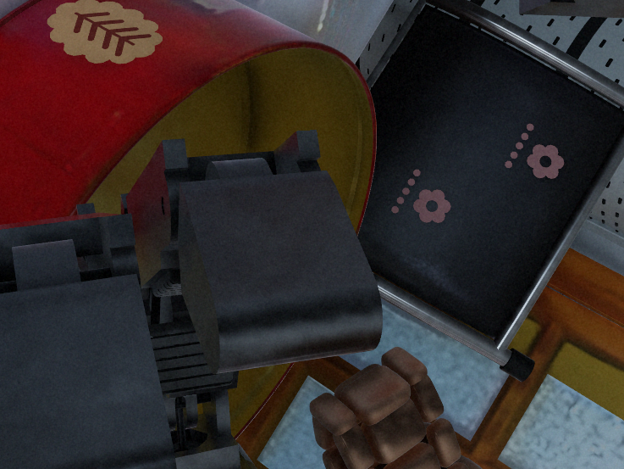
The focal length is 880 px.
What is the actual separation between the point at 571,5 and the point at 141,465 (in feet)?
0.235

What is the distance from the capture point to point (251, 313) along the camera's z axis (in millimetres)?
113

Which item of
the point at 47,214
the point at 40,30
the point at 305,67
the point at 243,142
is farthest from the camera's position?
the point at 243,142

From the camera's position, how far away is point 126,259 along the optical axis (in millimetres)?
123

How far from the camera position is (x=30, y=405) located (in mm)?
106

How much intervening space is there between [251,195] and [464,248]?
100.7 cm

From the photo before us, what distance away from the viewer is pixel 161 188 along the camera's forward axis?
0.448 feet

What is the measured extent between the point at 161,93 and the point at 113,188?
0.477 ft

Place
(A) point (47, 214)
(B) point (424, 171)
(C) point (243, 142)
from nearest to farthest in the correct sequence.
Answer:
(A) point (47, 214), (C) point (243, 142), (B) point (424, 171)

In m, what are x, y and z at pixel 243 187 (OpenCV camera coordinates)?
(-0.010, -0.007, 0.128)

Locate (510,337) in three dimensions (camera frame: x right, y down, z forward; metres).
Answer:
(0.251, 0.130, 1.119)

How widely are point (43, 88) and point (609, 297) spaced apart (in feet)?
4.142

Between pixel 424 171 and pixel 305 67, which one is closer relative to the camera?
pixel 305 67

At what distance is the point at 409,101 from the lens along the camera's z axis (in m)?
1.123

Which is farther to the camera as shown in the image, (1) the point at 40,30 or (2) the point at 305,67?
(2) the point at 305,67

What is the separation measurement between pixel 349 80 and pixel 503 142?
0.701 metres

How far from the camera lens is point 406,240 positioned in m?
1.112

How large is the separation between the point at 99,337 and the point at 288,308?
0.024 m

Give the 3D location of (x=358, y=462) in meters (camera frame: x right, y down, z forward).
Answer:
(0.006, 0.029, 0.111)

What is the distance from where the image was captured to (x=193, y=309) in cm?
12.6

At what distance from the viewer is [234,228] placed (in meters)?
0.121

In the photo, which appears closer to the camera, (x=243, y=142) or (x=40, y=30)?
(x=40, y=30)

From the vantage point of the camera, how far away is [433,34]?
113.5 centimetres
